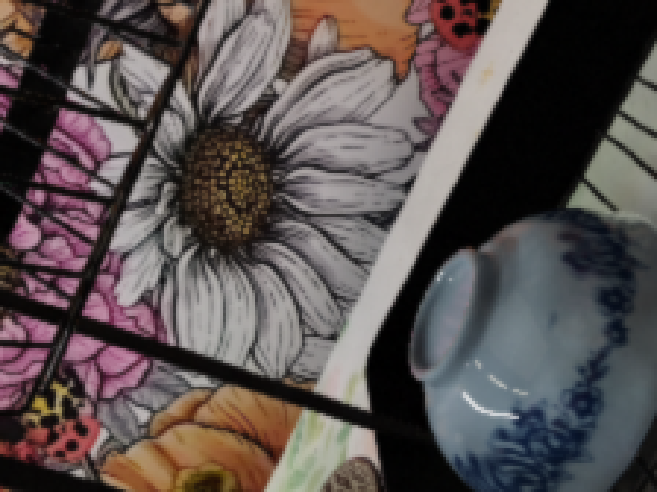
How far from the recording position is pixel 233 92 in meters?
0.761

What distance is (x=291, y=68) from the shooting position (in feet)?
2.487

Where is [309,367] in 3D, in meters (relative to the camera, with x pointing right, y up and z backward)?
(-0.015, -0.108, -0.848)

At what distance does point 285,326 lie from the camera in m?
0.833

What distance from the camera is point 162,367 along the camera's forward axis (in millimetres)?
837

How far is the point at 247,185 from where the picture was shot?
78.7 centimetres

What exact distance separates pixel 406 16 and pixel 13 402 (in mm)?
467

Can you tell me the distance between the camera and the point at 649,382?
281mm

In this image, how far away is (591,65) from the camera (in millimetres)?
387

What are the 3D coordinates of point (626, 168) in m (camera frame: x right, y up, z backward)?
(0.134, 0.035, -0.416)

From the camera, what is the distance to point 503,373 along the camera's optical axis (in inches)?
11.60

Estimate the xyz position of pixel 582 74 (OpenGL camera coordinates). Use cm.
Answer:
(10.7, 7.2, -38.9)

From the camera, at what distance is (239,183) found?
786 mm
